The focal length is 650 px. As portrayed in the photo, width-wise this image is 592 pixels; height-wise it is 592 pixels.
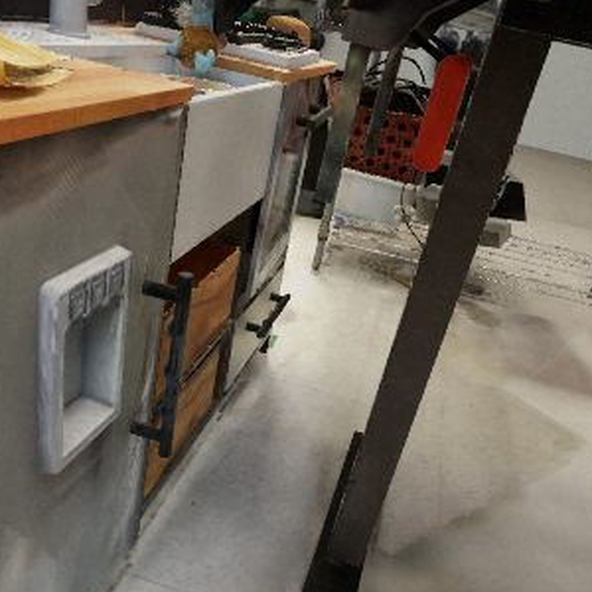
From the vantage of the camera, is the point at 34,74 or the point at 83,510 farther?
the point at 83,510

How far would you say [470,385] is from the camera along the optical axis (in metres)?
1.487

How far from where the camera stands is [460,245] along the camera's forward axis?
0.649 metres

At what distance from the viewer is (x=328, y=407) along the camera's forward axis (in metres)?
1.274

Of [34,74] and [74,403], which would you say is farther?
[74,403]

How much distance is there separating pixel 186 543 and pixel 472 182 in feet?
1.928

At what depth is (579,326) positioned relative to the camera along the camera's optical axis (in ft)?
6.552

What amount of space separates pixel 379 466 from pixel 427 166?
1.205ft

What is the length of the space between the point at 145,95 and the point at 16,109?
14.8 cm

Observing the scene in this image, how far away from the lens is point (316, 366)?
142.8 cm

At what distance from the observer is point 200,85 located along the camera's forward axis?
917 millimetres

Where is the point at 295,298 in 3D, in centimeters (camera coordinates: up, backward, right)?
(-1.7, -175.9, -0.5)

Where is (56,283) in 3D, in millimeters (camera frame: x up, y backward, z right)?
(7, -445, -164)

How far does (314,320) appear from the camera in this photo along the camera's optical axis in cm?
165.3

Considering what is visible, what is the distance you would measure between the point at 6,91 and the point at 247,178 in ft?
1.515

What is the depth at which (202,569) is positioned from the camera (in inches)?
32.08
